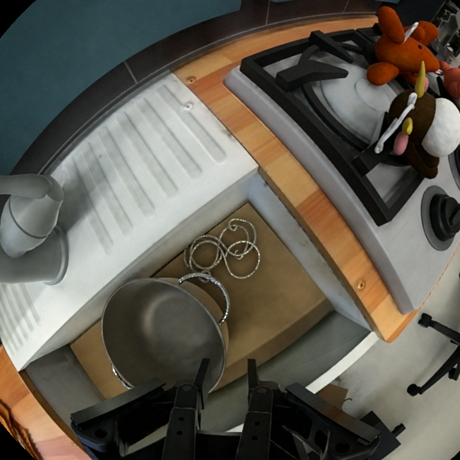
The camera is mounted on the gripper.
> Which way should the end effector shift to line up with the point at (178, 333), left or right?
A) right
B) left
B
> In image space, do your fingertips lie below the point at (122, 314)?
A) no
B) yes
B
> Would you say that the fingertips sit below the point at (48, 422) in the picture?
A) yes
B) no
B
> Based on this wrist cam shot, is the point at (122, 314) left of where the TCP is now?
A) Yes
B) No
A
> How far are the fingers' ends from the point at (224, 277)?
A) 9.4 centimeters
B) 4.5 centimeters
A
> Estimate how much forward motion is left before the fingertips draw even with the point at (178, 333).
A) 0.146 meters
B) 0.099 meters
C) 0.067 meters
C
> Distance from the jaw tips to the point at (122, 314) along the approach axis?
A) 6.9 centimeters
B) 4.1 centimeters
B
